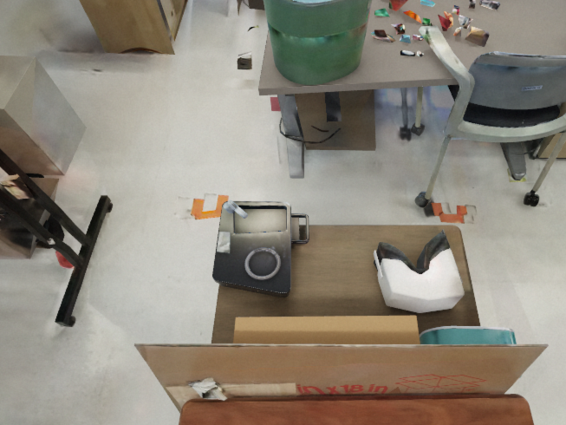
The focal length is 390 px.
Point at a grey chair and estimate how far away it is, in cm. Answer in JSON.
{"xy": [496, 88], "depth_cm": 133.1}
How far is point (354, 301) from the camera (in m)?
0.92
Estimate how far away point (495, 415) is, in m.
0.67
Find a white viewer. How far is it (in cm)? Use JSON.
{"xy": [403, 293], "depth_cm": 83.1}
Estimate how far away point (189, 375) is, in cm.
63.8
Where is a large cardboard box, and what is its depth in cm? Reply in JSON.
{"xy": [178, 362], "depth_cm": 60.3}
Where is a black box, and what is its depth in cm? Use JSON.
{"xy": [241, 263], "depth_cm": 90.7}
